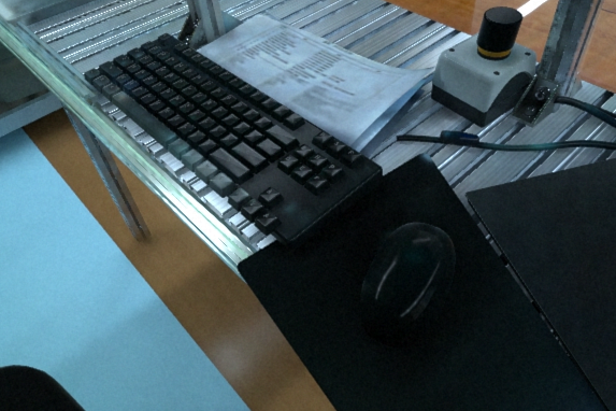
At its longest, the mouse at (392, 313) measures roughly 3.9 in.
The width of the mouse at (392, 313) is 2.3 in.
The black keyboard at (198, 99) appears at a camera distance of 20.4 in.
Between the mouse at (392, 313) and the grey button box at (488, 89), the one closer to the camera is the mouse.
